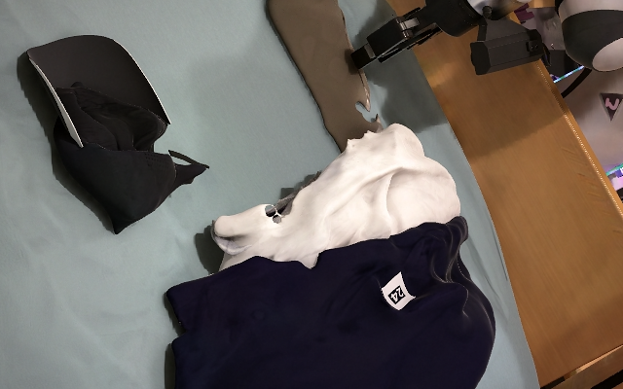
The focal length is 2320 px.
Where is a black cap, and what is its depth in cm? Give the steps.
Position in the image: (98, 123)
Opposite edges: (50, 42), (161, 203)
Span in the image = sqrt((161 - 50)^2 + (203 - 42)^2) = 196 px
True span ≈ 21.5 cm
Depth = focal length * true span / span in the image = 2320 * 21.5 / 196 = 254.5 cm
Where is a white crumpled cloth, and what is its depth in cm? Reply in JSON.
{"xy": [345, 208], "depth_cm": 245.8}
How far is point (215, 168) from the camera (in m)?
2.529
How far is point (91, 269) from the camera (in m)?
2.323
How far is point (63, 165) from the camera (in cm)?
235.6
